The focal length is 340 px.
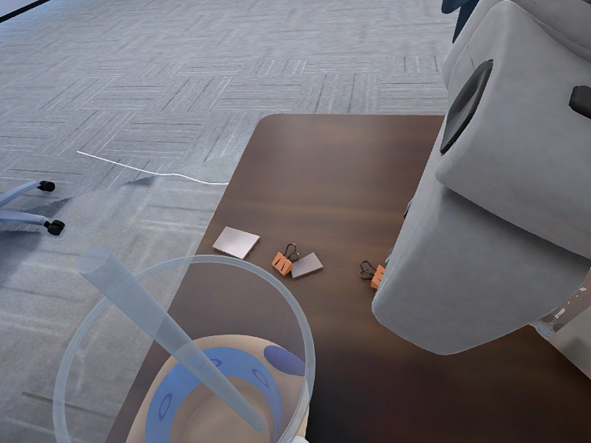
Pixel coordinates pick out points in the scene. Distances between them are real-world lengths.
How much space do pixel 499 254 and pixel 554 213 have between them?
0.071 feet

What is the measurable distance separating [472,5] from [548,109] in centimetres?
157.3

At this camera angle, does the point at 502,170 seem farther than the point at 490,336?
No

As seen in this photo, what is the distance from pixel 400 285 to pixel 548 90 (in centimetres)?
7.6

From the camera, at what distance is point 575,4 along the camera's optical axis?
0.334ft

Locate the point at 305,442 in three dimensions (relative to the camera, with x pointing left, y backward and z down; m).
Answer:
(-0.005, -0.186, 0.122)

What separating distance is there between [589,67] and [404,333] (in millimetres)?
112

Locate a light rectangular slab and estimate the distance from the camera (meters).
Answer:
(231, 246), 0.338 meters

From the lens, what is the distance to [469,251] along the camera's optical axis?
114 millimetres

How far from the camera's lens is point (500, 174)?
0.313 feet

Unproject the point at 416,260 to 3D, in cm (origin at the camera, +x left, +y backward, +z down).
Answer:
(-4.2, -12.1, 1.4)

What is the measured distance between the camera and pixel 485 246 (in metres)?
0.113

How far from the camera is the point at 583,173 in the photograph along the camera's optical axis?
92mm

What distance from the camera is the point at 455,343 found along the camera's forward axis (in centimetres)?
13.9

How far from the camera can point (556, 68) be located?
10.4 cm

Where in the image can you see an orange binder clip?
[280,263]

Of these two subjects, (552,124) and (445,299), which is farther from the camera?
(445,299)

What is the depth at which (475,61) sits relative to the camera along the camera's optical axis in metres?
0.123

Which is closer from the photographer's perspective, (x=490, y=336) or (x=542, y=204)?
(x=542, y=204)
